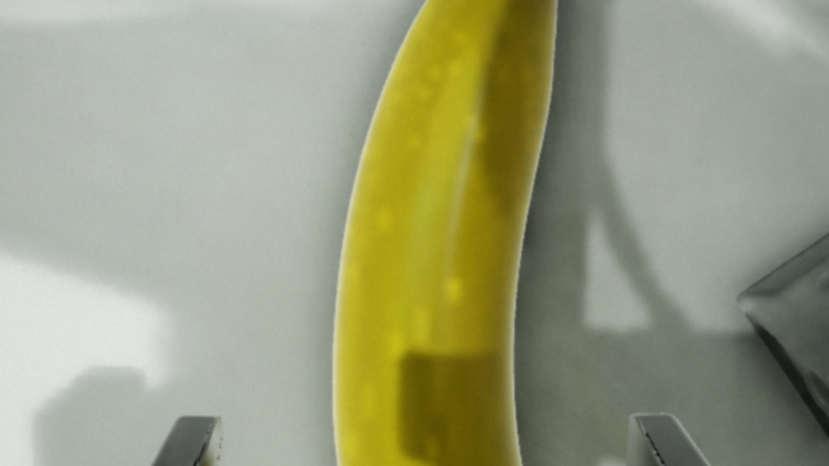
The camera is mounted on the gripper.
Could you estimate how far the yellow banana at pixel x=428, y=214 is from the camera? Spell it out.

twenty centimetres

Compute the distance from the fingertips to the spot at pixel x=463, y=136. Spell it out.

six centimetres

What left-right and up-down translation of the end effector aligns it with the yellow banana, leaving depth alone? Spell it out.

right zero centimetres and up three centimetres

